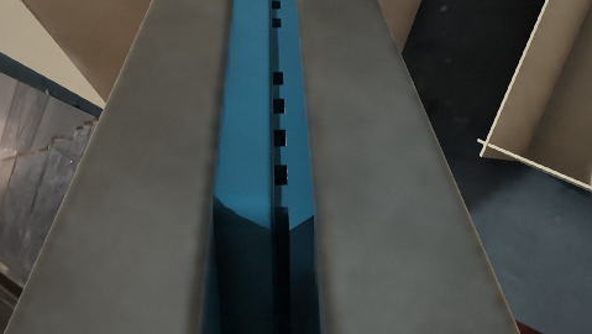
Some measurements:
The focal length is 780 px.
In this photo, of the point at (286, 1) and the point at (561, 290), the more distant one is the point at (561, 290).
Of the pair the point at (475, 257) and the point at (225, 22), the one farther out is the point at (225, 22).
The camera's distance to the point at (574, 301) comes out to 26.3 cm.
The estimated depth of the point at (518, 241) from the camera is 27.3 cm.
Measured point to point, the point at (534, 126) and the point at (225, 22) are 22.6 cm apart.
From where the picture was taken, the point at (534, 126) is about 26.5 cm away.
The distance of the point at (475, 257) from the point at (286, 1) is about 3.7 cm.
